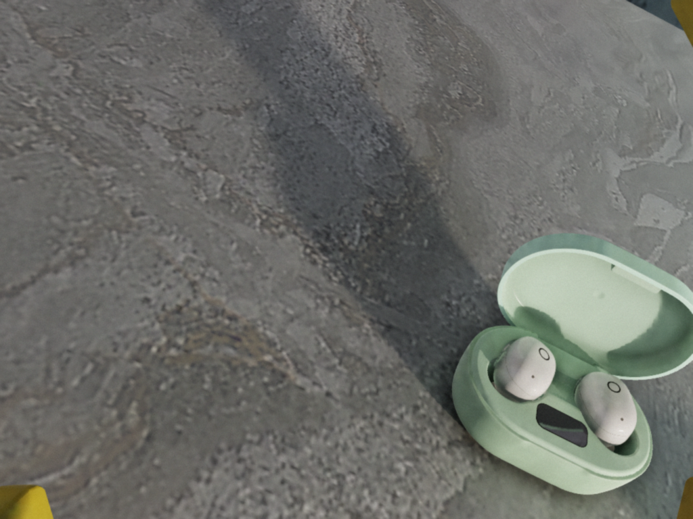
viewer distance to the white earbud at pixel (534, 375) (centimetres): 20.8
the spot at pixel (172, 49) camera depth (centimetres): 28.1
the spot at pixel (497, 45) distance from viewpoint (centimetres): 38.7
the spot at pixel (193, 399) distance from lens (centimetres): 19.1
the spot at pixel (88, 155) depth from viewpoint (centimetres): 23.1
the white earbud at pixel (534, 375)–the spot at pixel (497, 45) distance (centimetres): 22.9
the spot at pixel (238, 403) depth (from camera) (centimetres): 19.5
